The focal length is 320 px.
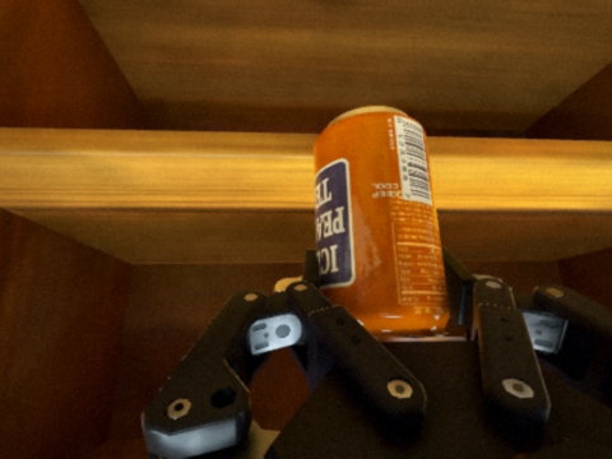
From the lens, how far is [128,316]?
57.7 cm

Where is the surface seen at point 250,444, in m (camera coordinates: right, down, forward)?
(-0.013, 0.049, 0.073)

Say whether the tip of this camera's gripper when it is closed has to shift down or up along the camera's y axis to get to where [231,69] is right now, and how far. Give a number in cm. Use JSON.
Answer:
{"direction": "up", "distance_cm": 29.9}

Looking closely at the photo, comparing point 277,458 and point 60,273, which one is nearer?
point 277,458

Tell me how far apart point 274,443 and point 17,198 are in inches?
14.00

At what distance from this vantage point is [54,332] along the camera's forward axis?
39.3 centimetres

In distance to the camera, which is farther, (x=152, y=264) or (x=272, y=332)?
(x=152, y=264)

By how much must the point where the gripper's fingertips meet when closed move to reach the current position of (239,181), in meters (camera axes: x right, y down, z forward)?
(-0.093, -0.059, 0.106)

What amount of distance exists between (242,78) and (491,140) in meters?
0.47

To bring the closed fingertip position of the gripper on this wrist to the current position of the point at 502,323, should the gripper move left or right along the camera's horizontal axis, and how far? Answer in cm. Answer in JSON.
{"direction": "right", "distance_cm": 2.1}

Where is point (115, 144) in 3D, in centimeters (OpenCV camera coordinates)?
(-13.8, -6.1, 23.1)

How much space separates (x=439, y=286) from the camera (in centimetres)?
12.9

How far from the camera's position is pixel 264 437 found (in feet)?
0.24

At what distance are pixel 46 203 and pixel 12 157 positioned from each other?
0.10m

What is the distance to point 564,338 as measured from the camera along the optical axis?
118 mm

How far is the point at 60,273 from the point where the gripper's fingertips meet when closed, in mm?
418

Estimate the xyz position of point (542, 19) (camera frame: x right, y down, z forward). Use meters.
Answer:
(0.356, -0.316, 0.487)

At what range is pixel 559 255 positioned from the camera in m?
0.63

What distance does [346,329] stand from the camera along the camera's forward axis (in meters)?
0.09

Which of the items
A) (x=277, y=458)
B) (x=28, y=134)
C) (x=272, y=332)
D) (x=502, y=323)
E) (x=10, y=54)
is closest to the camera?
(x=277, y=458)

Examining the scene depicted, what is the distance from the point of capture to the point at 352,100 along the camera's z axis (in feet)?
2.13

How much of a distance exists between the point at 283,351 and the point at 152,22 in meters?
0.57

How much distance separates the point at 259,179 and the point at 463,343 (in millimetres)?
213

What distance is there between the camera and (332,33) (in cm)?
50.1

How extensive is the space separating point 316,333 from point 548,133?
0.83m

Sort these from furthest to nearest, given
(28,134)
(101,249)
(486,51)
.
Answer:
(486,51)
(101,249)
(28,134)

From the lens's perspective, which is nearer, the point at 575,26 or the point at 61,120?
the point at 61,120
